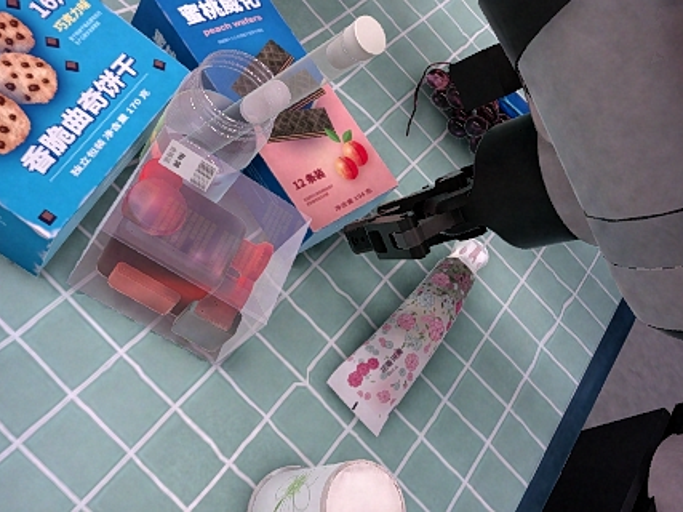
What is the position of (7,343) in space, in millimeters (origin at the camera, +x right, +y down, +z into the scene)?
(-192, 50, 424)

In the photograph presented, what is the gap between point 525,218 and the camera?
39.2 centimetres

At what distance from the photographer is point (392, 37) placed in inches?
28.10

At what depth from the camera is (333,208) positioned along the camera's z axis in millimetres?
522

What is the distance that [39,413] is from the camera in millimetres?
418

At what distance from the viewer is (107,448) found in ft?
1.41

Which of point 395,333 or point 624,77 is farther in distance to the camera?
point 395,333

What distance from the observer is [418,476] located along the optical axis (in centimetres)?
52.9

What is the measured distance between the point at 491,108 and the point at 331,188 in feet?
0.76

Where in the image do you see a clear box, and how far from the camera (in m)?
[162, 272], 0.408 m

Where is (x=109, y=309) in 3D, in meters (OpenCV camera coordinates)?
(-0.145, 0.034, 0.462)

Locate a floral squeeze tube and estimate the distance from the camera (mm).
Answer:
(395,359), 537 mm

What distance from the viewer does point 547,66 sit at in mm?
240

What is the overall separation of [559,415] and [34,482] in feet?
1.36

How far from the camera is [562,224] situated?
0.38m

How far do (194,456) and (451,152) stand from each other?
37.4 centimetres

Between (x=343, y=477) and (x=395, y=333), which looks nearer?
(x=343, y=477)

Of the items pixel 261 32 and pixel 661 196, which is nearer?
pixel 661 196

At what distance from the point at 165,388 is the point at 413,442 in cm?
18.7
